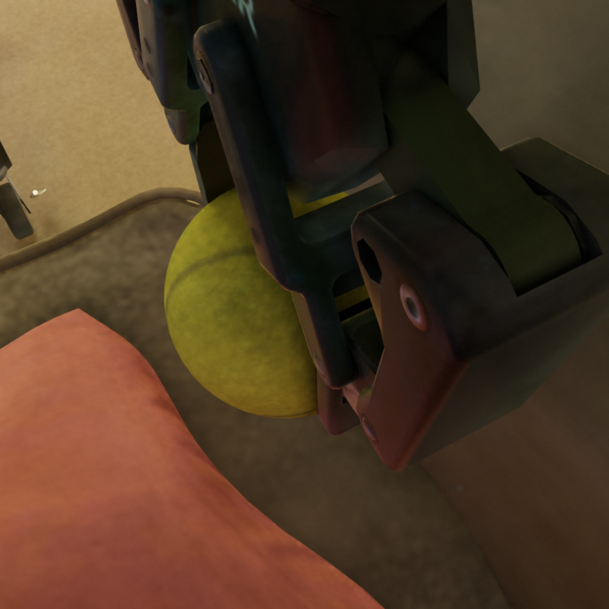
Between the spot at x=204, y=141 and the spot at x=172, y=163, the object deeper in the scene is the spot at x=172, y=163.
The spot at x=436, y=477 has a depth from the camera of 32 cm.
In this photo, of the spot at x=545, y=19 and the spot at x=369, y=589, the one closer to the camera is the spot at x=545, y=19.
The camera's distance to the spot at x=132, y=267 comes out to 35 cm.
From the lens, the spot at x=347, y=454 is about 32 cm away.
